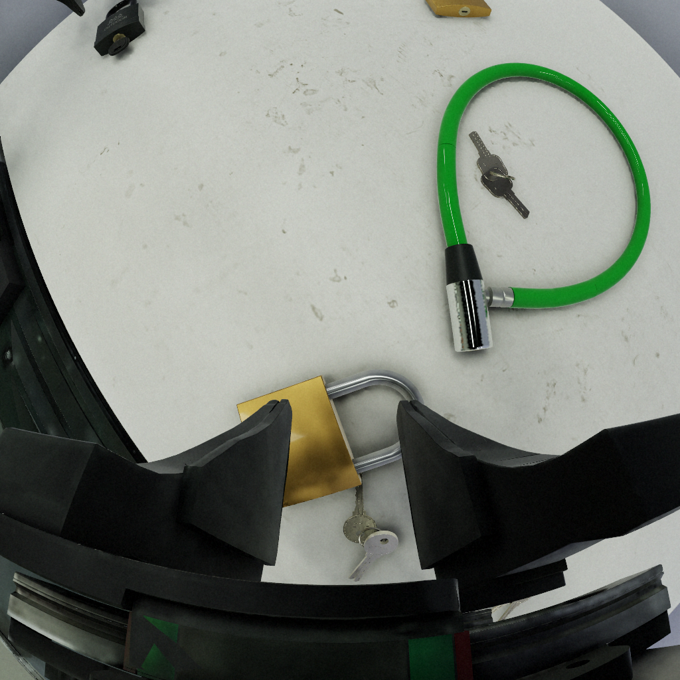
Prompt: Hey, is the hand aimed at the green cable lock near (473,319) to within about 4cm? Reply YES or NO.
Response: NO

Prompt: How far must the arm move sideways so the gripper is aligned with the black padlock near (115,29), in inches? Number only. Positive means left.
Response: +8.9

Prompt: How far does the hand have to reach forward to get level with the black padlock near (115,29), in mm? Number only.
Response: 286

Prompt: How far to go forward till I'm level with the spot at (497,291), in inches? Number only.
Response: 2.6

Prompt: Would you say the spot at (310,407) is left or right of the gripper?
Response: left

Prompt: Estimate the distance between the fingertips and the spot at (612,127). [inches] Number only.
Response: 12.4

